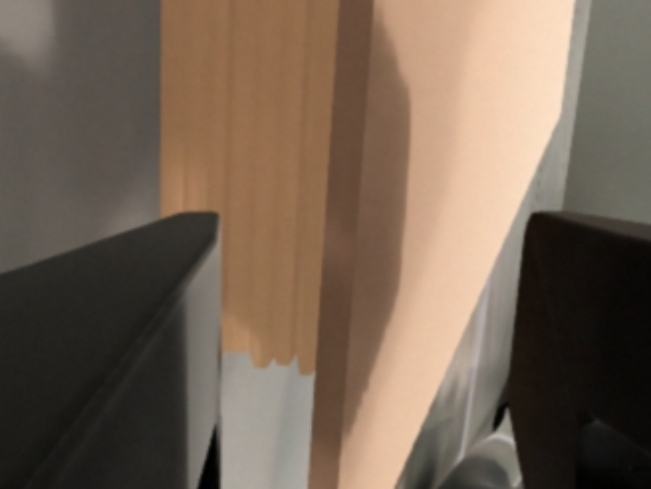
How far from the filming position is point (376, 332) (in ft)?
0.27

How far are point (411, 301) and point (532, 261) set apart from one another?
0.062 ft

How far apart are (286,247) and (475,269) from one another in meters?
0.03

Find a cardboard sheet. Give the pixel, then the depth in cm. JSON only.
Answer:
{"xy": [441, 92], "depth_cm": 9.1}

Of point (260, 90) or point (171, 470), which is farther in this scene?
point (260, 90)

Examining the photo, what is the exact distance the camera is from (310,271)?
99 millimetres

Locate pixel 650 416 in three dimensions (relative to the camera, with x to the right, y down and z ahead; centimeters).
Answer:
(1.4, 0.8, 5.6)

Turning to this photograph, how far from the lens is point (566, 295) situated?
0.07m

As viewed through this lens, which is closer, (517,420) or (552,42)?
(517,420)

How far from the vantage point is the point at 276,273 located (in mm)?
101

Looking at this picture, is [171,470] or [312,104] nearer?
[171,470]

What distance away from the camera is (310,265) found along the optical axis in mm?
99

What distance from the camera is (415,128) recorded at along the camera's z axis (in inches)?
3.28

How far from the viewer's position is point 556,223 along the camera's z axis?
0.07 m

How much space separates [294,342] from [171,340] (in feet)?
0.22

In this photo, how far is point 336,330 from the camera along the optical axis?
7.4 centimetres

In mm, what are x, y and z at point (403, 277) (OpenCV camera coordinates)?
(6, 2, 88)
